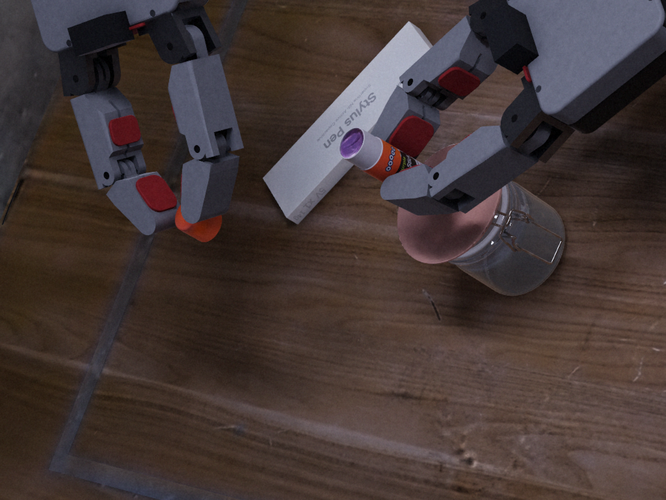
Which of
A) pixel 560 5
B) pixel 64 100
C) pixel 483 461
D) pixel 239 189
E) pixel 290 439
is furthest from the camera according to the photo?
pixel 64 100

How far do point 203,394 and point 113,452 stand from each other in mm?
110

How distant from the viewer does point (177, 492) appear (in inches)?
79.69

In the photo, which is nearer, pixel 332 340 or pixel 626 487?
pixel 626 487

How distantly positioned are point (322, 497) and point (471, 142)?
0.370m

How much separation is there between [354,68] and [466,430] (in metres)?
0.401

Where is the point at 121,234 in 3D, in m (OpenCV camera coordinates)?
(-0.197, -0.014, 2.215)

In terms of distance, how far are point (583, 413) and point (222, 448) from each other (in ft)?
1.225

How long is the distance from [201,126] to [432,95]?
17.3cm

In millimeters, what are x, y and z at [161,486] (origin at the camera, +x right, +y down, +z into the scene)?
(-147, 202, 2040)

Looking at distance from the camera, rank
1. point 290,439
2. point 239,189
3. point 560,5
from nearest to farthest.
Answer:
point 560,5 < point 290,439 < point 239,189

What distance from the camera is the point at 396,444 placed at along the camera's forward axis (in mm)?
1878

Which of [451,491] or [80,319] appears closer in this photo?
[451,491]

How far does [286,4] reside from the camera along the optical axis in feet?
7.176

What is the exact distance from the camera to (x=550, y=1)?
1.667 metres

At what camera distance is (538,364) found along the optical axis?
1.813m

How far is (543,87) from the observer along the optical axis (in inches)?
64.68

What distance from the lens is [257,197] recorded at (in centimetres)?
210.7

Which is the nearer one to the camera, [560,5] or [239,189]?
[560,5]

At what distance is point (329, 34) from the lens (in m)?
2.130

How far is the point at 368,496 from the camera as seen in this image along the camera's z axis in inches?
73.84

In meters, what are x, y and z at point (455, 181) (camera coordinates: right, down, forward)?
(0.087, -0.048, 1.684)

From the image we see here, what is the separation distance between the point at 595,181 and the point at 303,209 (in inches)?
11.96
